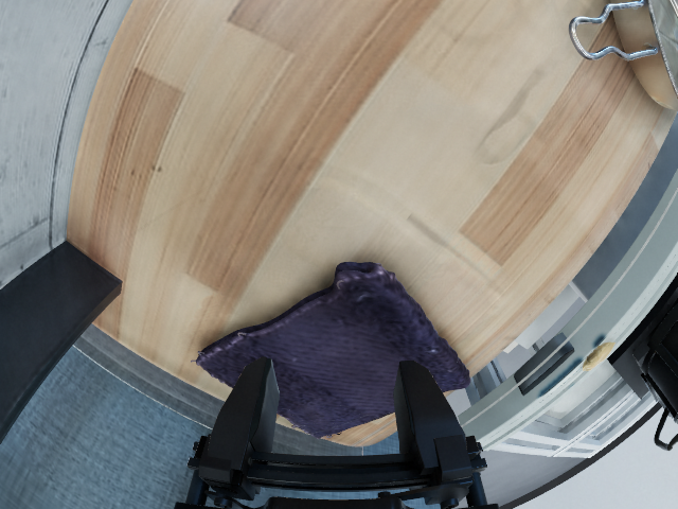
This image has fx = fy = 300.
Query: Estimate the true distance between pixel (303, 21) and pixel (124, 239). Measure in centimetres. Return JSON.
Result: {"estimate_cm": 12.2}
Query: Estimate how far from the lens pixel (124, 239) is. Measure in centimetres. Return JSON.
Result: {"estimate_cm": 11.7}
Query: How far is pixel (489, 134) from where the picture was taken? Measure in centimetres. Return JSON.
Result: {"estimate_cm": 9.5}
Query: Of the two, pixel (343, 246) and pixel (632, 417), which one is farther back? Return JSON.
Result: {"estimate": "pixel (632, 417)"}
Query: Find the distance between pixel (357, 54) and the camera. Measure in centimetres. Return JSON.
Result: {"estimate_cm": 8.4}
